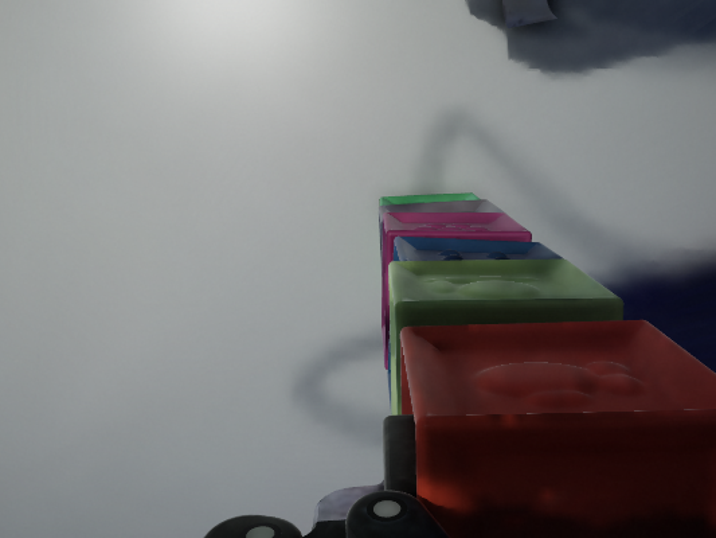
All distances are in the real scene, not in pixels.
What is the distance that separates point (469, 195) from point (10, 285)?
10.47 inches

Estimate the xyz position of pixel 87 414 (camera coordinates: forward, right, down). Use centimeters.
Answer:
(47.2, -15.9, 8.6)

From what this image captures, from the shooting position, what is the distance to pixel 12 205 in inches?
17.66

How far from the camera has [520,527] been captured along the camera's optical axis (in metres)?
0.13

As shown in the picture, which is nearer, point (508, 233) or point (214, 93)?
point (508, 233)

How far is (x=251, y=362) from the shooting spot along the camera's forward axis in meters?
0.47

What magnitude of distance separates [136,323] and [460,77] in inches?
9.08

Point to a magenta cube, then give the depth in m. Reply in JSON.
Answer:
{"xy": [402, 222], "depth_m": 0.332}

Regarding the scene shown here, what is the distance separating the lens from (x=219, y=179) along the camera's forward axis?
0.45 meters

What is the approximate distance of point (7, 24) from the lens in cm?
43.0

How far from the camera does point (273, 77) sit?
0.43 metres

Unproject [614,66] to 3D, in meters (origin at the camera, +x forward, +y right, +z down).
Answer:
(0.431, 0.141, -0.111)

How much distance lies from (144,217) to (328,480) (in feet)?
0.62

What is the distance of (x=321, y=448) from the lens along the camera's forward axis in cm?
47.5

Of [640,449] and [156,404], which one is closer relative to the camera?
[640,449]

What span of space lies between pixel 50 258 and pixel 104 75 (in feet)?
0.35

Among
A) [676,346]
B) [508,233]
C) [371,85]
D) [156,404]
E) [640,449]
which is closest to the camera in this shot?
[640,449]

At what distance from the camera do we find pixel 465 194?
0.44 metres
